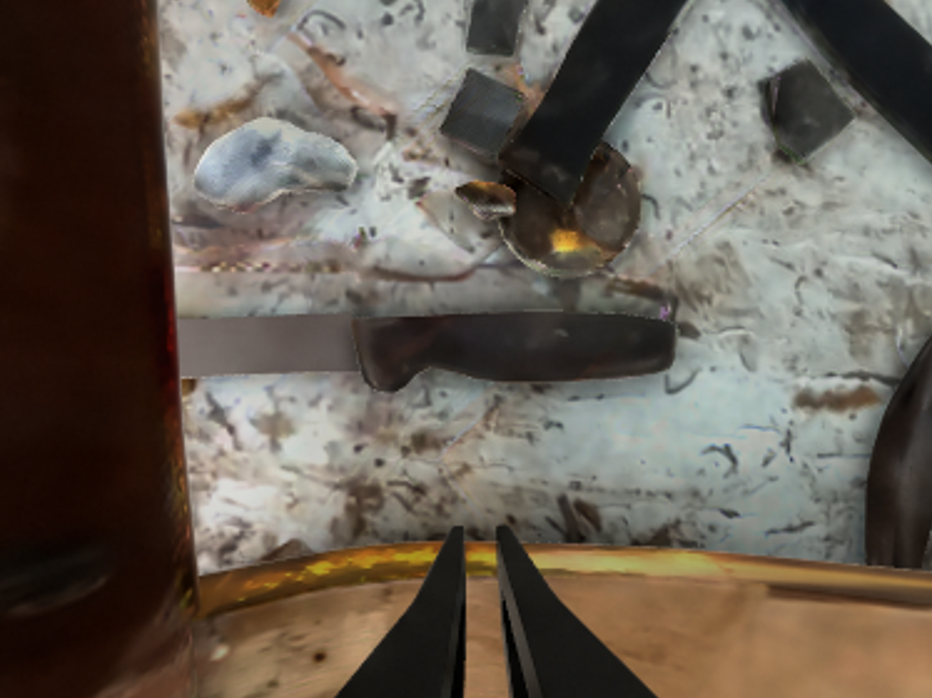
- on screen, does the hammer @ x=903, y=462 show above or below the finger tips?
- above
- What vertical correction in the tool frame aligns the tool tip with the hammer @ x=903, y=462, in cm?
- 2.2 centimetres down
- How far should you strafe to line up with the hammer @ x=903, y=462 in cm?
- 19.6 centimetres right
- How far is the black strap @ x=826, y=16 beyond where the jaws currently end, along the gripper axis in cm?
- 16.0 centimetres
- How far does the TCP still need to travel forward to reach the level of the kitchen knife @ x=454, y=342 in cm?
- 9.1 centimetres
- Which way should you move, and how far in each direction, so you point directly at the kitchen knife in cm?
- 0.9 centimetres left, then 2.8 centimetres up
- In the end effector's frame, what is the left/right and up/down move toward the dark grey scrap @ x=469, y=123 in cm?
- 0.1 centimetres left, then 12.6 centimetres up
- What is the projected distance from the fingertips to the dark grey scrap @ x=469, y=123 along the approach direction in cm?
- 14.4 centimetres
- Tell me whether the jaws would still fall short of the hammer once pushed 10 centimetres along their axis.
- no
